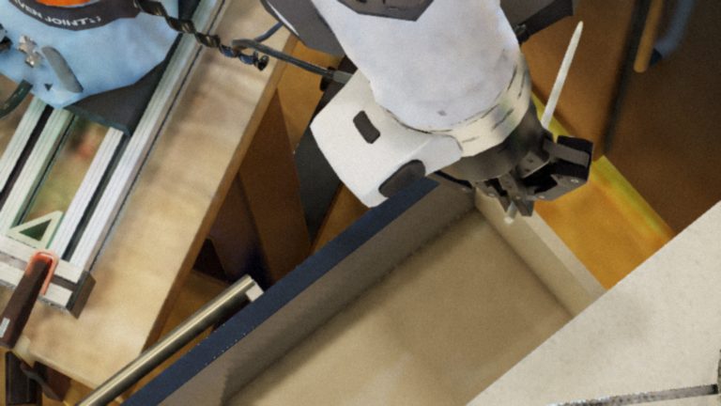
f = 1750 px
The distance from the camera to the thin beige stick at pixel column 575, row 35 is 4.3 feet.
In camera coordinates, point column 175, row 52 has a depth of 5.2 feet.
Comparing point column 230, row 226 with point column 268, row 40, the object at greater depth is point column 230, row 226.
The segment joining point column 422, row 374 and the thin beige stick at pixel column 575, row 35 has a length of 1.2 feet.
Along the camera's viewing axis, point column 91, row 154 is 5.2 feet out.
